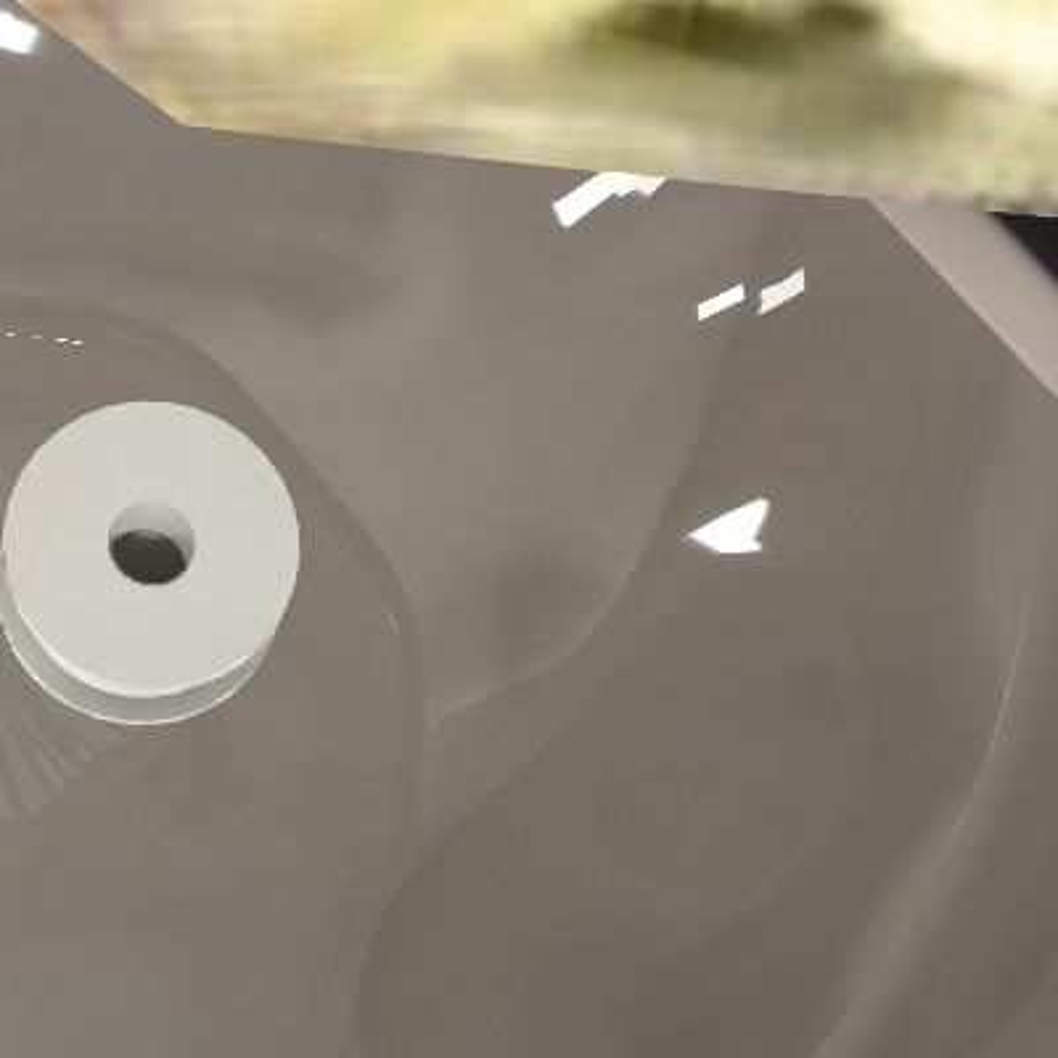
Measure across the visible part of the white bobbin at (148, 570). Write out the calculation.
True size ≈ 2.3 cm
Edges: (148, 402), (148, 724)
Size in the image = 724 − 402 = 322 px
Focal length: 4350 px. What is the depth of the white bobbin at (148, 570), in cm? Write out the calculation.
Depth = focal length × true size ÷ size in the image = 4350 × 2.3 ÷ 322 = 31.1 cm
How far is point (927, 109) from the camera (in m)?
0.10
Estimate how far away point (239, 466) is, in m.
0.30
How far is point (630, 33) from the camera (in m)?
0.10
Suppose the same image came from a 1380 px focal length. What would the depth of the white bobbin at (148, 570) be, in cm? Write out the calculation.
Depth = focal length × true size ÷ size in the image = 1380 × 2.3 ÷ 322 = 9.9 cm
